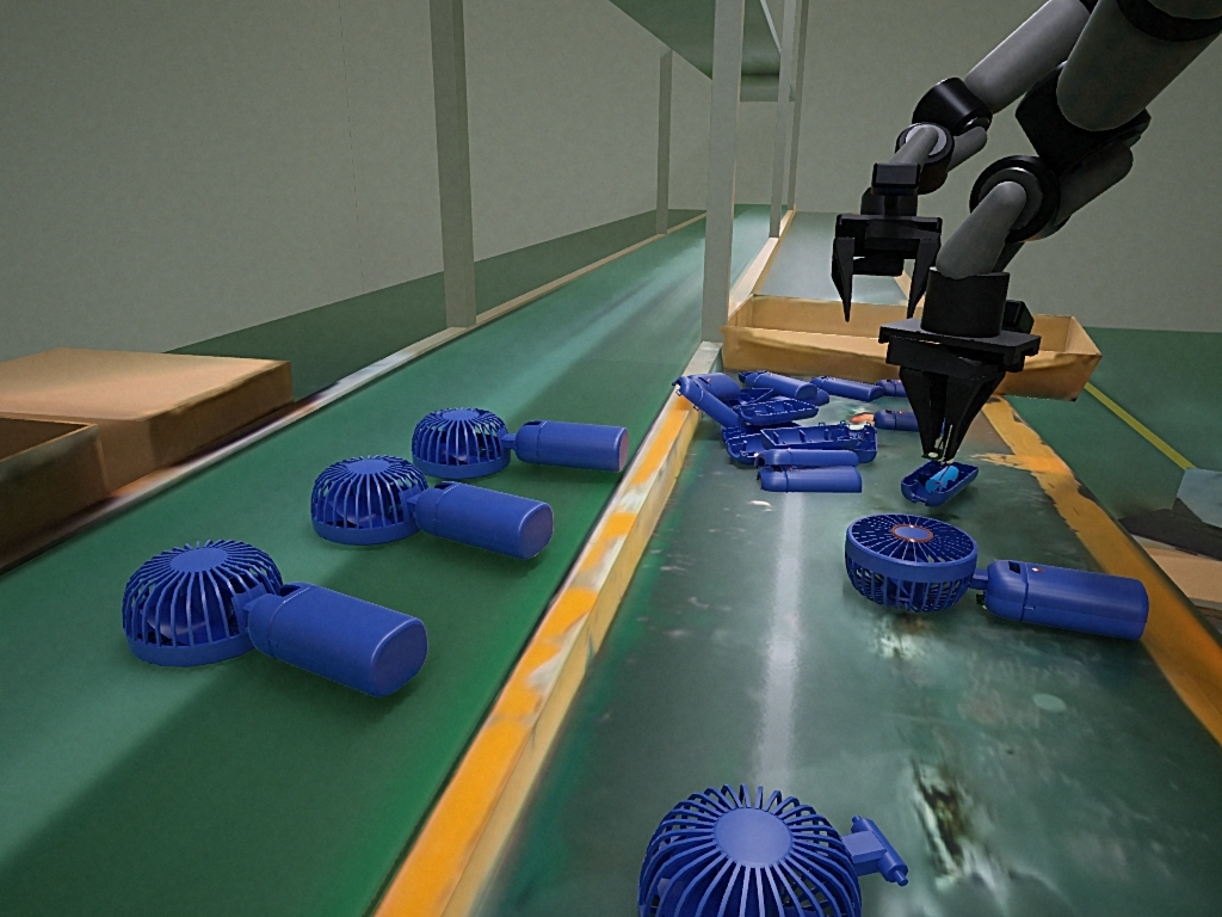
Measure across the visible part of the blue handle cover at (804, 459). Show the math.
True span ≈ 9.5 cm
Endpoints: (755, 459), (858, 459)
Span in the image = 858 - 755 = 103 px
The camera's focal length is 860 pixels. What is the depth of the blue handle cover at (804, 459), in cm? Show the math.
Distance = focal length * true span / span in the image = 860 * 9.5 / 103 = 79.3 cm
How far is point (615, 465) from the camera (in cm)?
70.4
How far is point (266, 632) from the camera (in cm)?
44.0
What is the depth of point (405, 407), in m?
0.92
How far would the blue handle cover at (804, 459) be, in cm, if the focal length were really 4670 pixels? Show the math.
Distance = focal length * true span / span in the image = 4670 * 9.5 / 103 = 430.7 cm
